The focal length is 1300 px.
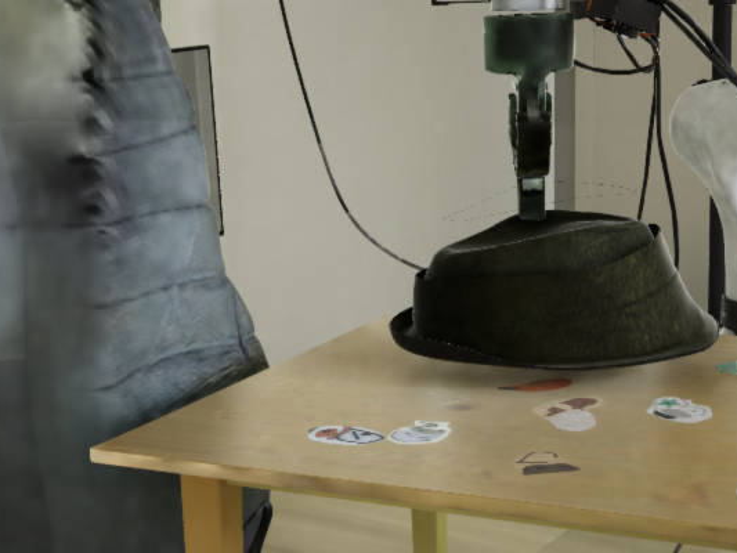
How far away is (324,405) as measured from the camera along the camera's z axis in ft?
3.26

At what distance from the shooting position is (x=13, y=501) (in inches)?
43.80

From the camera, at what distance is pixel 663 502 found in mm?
757

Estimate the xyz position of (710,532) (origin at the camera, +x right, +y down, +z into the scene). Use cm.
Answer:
(18.8, 14.1, 71.7)

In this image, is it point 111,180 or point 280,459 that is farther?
point 111,180

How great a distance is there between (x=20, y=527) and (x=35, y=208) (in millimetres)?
272

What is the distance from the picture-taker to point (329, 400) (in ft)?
3.31

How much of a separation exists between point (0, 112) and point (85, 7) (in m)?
0.12

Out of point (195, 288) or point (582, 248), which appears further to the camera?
point (195, 288)

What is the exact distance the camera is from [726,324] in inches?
58.63

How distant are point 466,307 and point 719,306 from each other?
1240 millimetres

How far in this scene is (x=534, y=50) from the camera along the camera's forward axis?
3.463 feet

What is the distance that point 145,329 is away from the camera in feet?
3.59

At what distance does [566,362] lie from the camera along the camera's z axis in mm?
1018

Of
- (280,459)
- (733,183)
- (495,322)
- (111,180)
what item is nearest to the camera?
(280,459)

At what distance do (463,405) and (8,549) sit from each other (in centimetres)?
42.8

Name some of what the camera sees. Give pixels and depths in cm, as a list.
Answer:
- black hat (498, 318): 103.0 cm

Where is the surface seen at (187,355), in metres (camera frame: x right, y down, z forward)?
(-0.155, 0.068, 1.121)
